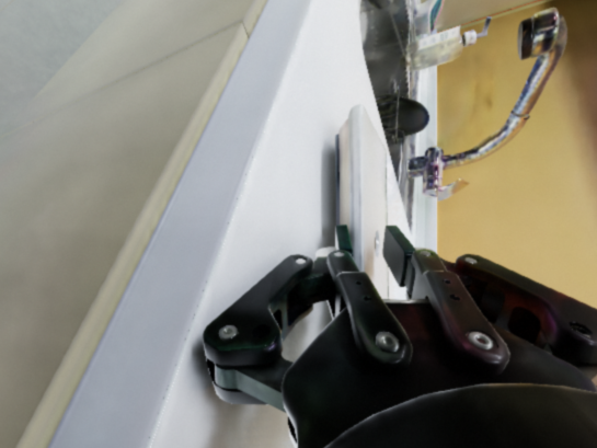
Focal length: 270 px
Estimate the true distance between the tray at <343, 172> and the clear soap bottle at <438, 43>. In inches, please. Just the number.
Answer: 33.7
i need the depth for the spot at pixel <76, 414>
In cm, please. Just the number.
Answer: 9.2
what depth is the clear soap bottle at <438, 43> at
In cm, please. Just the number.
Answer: 76.7
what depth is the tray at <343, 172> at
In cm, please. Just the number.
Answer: 17.2
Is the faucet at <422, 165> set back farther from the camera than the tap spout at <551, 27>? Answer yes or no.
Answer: yes
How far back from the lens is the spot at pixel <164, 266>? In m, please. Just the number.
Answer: 0.110
